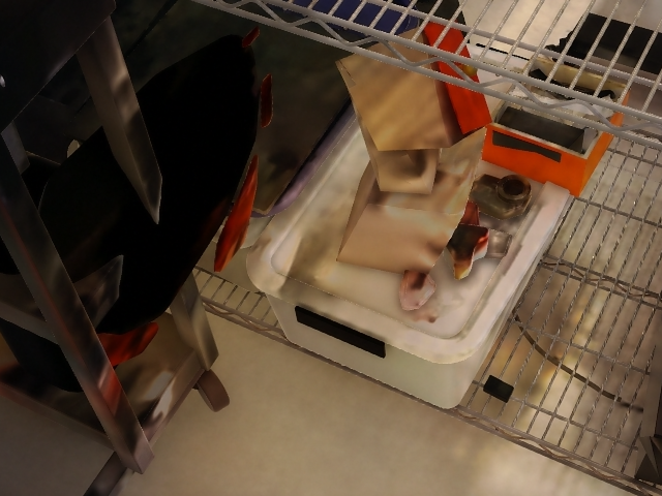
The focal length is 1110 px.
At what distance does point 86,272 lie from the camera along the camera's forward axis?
1.185 meters

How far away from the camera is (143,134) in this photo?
1121mm

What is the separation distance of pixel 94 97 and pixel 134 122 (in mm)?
50

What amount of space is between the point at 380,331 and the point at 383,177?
0.184 metres

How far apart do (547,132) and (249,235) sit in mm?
383

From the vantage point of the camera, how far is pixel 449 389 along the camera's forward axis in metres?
1.315

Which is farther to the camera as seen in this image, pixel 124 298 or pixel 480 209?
pixel 480 209

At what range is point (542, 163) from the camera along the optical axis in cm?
133.9

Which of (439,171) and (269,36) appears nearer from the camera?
(439,171)

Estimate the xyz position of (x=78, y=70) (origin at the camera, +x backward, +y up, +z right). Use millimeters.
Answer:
(-1525, 243, -347)

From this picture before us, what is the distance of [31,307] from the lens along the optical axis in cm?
117.1

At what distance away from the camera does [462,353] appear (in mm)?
1228

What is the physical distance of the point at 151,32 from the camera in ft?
4.964

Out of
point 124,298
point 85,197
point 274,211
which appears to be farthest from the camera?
point 274,211

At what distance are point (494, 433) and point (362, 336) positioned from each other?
0.243m

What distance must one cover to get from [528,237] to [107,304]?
49.5 cm

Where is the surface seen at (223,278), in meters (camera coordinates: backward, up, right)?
(-1.514, -0.042, -0.146)

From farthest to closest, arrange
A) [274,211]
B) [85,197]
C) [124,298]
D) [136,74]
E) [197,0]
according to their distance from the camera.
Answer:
1. [136,74]
2. [274,211]
3. [124,298]
4. [85,197]
5. [197,0]

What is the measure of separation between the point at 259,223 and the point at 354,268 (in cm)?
13.6

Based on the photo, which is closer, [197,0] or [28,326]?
[197,0]

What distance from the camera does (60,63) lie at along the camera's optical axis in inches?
37.60

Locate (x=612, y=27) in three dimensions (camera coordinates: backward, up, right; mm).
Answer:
(-1794, 360, 460)

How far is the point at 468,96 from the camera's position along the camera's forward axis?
3.773 feet
